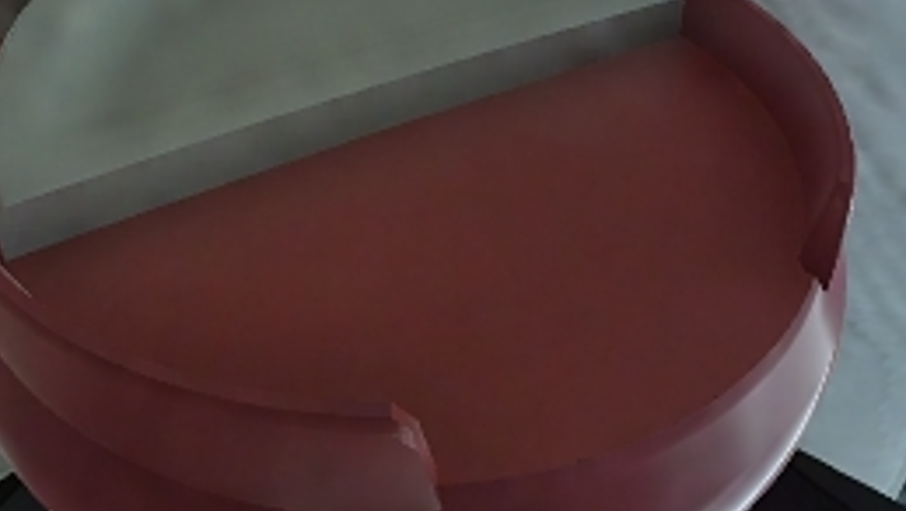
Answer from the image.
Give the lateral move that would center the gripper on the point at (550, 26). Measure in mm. Right by 15 millimeters.
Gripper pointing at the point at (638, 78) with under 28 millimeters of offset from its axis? No.
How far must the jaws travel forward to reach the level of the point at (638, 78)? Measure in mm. 6 millimeters.
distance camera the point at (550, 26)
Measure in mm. 89 millimeters.
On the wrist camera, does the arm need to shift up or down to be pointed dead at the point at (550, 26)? Up.
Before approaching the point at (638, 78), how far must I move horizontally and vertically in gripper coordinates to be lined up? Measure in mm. Right by 24 millimeters and up by 52 millimeters.
